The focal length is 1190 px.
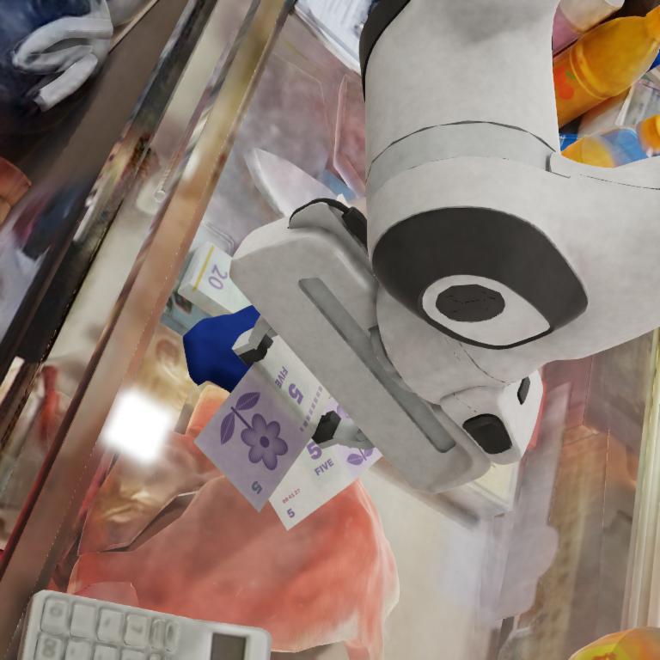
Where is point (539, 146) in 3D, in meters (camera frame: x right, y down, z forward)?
(0.097, -0.085, 0.551)

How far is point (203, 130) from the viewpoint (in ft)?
3.175

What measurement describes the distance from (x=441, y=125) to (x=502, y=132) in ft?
0.092

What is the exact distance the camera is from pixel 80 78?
5.048 ft

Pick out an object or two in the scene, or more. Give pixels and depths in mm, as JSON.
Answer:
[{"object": "orange drink bottle", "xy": [614, 46], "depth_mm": 1100}]

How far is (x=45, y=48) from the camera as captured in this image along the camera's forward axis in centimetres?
153.4

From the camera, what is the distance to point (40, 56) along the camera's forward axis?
1.512 meters

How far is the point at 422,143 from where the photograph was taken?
21.45 inches

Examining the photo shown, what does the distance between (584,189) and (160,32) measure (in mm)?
1002

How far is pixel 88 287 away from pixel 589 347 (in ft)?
1.968

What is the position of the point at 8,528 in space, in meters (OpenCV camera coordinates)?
(-0.258, 0.159, 0.953)

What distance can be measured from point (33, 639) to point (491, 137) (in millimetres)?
417

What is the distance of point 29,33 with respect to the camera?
1544mm

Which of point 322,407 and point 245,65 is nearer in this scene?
point 322,407

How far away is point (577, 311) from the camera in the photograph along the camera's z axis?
1.880ft

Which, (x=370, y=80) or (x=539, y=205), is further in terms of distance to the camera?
(x=370, y=80)

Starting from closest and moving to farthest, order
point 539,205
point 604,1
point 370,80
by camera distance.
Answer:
point 539,205 → point 370,80 → point 604,1

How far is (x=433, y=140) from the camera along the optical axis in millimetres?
542
